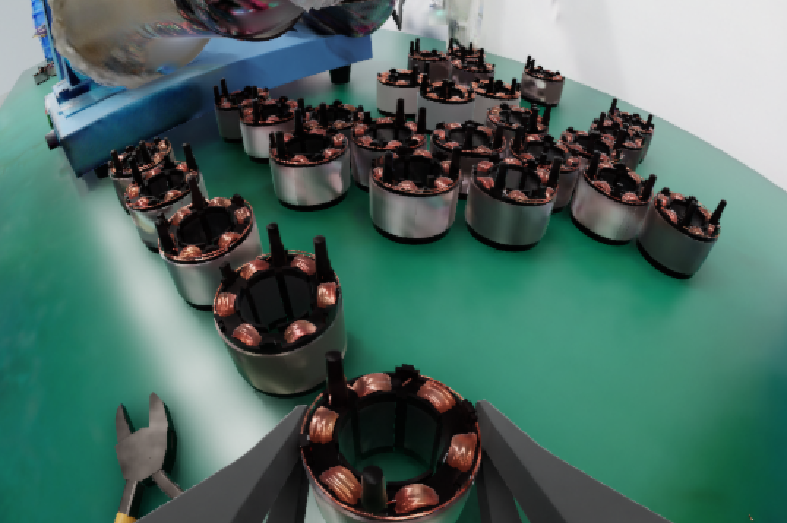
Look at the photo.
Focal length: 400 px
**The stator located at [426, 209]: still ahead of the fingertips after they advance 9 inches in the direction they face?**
Nope.

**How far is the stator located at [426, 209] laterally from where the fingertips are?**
0.7 inches to the right.

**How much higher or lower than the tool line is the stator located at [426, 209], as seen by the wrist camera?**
1.3 inches up.

